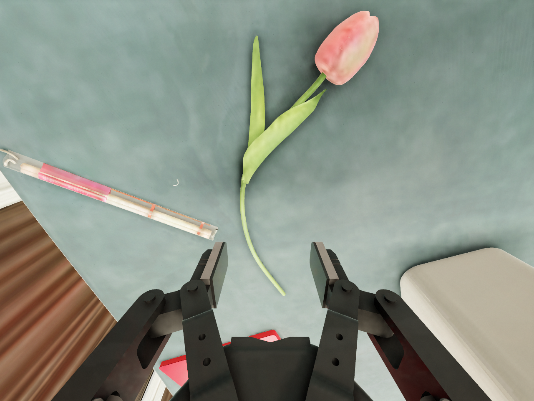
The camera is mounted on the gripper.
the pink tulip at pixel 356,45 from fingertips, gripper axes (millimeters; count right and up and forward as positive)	(59, 134, 51)
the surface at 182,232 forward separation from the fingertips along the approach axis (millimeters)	87
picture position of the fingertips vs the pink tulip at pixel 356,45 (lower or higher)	lower
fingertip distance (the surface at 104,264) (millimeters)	239
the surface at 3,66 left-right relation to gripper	left
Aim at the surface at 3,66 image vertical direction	up
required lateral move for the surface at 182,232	left
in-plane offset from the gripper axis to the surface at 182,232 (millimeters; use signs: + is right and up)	(-101, -37)
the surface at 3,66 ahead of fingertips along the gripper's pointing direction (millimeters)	81
